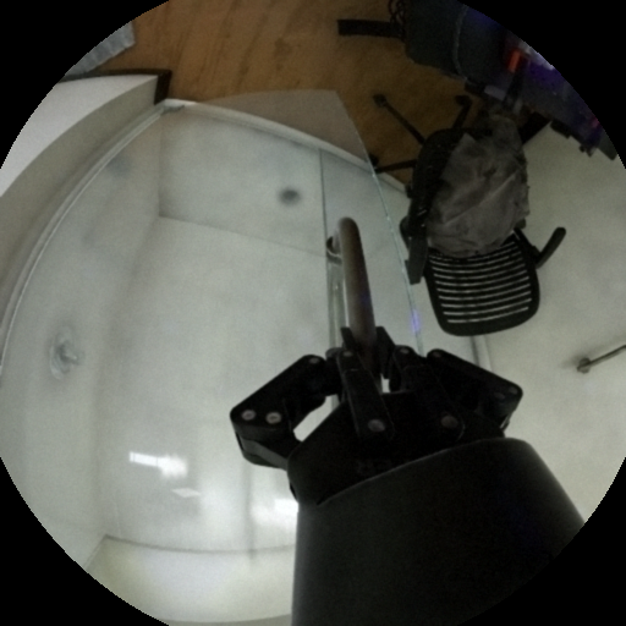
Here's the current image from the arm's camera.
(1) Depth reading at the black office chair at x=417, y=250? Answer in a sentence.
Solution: It's 57.9 centimeters away.
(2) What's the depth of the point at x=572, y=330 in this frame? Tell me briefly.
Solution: Roughly 47.0 centimeters from the viewpoint.
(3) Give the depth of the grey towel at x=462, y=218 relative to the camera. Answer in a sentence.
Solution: It's about 60.6 centimeters away.
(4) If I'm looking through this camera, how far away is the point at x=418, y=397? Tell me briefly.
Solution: Somewhere near 8.2 centimeters.
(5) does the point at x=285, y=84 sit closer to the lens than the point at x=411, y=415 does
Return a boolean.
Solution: false
